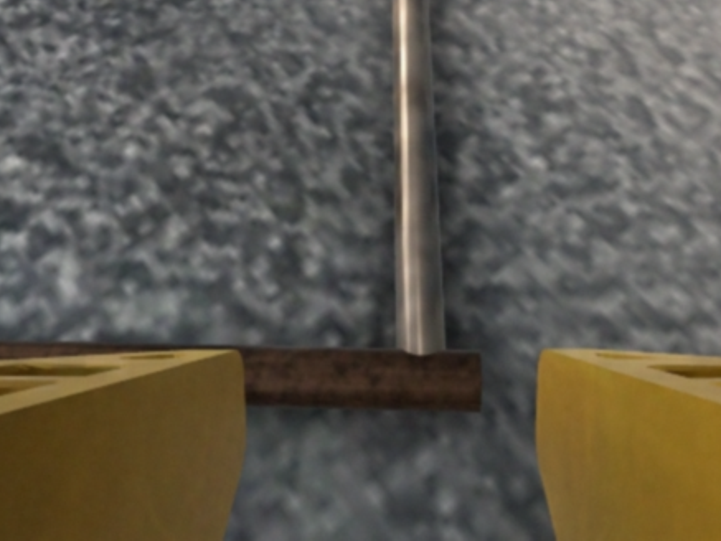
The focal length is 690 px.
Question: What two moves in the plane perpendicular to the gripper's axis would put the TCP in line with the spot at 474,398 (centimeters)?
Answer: Right: 1.4 centimeters, then down: 1.7 centimeters

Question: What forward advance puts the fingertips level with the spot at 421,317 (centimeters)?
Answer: 3.9 centimeters

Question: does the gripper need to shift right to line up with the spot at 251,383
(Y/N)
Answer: N

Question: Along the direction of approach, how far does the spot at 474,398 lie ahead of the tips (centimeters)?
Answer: 3.0 centimeters

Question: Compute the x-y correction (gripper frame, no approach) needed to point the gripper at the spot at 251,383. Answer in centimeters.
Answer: Left: 2.3 centimeters, then down: 1.5 centimeters

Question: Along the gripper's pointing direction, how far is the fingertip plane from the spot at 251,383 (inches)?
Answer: 1.2 inches

